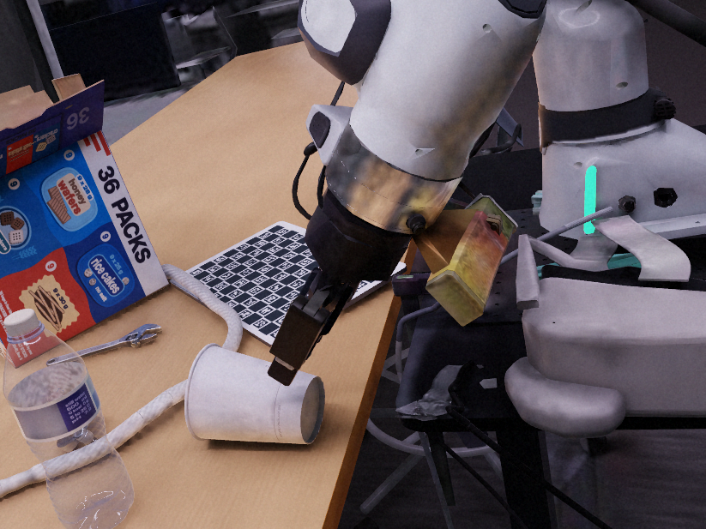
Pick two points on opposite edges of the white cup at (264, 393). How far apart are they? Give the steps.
Physical span ≈ 12.8 cm
Edges: (185, 391), (325, 395)
Apparent span = √((325 - 185)² + (395 - 391)²) = 140 px
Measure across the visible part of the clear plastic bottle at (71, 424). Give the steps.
Physical span ≈ 6.3 cm
Edges: (27, 444), (101, 412)
Apparent span = √((101 - 27)² + (444 - 412)²) = 81 px
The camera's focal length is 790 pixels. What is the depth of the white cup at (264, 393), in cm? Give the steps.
Distance = focal length × physical span / apparent span = 790 × 12.8 / 140 = 72.2 cm
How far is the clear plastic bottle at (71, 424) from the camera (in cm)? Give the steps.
Distance = focal length × physical span / apparent span = 790 × 6.3 / 81 = 61.4 cm
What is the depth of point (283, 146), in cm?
165.9
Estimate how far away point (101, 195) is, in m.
1.030
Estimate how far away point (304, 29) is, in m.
0.556
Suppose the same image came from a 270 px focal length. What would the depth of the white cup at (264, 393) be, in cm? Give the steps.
Distance = focal length × physical span / apparent span = 270 × 12.8 / 140 = 24.7 cm
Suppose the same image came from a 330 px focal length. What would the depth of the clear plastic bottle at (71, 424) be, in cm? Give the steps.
Distance = focal length × physical span / apparent span = 330 × 6.3 / 81 = 25.7 cm
